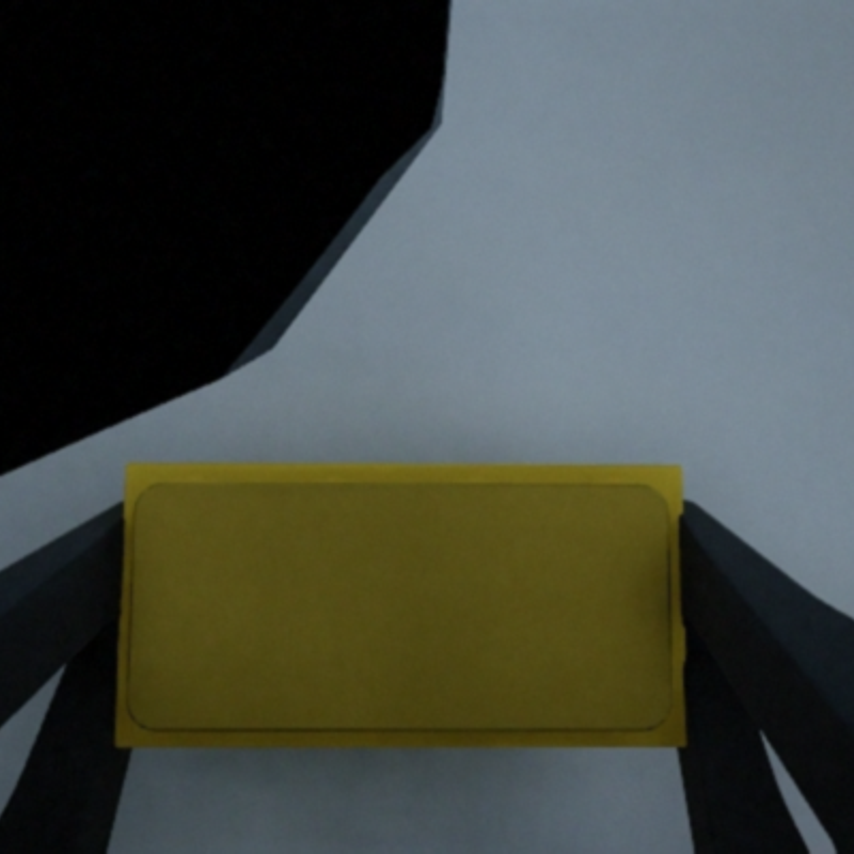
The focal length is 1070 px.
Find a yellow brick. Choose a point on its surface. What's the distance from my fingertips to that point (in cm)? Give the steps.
Where the fingertips would meet: pixel (409, 541), depth ≈ 13.2 cm
Yellow brick: pixel (261, 598), depth ≈ 11.5 cm
Ahead = object depth - fingertip depth = 11.5 - 13.2 = -1.7 cm
Right of the fingertips ≈ -1.5 cm
Down from the fingertips ≈ 0.4 cm
Straight-line distance = √(ahead² + right² + down²) = √((-1.7)² + (-1.5)² + 0.4²) = 2.3 cm
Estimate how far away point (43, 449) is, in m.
0.02
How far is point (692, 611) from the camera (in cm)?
11.4
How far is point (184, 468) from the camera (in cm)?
12.1
